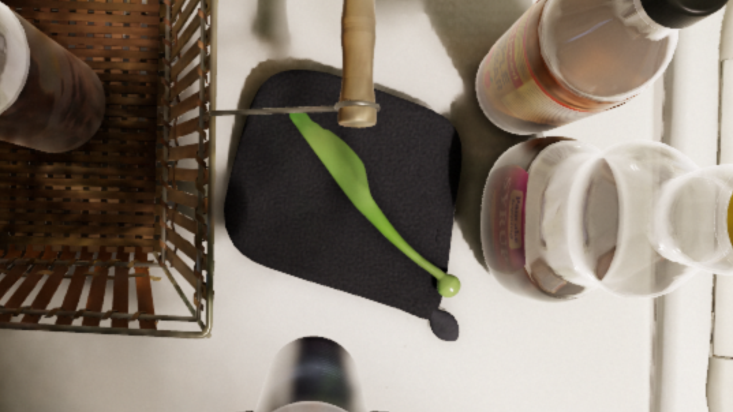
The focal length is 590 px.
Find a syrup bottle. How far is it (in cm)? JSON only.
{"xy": [549, 220], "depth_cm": 29.7}
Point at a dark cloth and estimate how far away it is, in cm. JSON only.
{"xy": [309, 225], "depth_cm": 39.4}
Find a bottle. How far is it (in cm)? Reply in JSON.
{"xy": [579, 21], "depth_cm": 26.6}
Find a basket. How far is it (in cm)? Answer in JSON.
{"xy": [361, 29], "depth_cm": 28.6}
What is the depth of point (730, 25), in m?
0.398
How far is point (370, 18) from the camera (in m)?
0.288
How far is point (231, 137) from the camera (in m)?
0.403
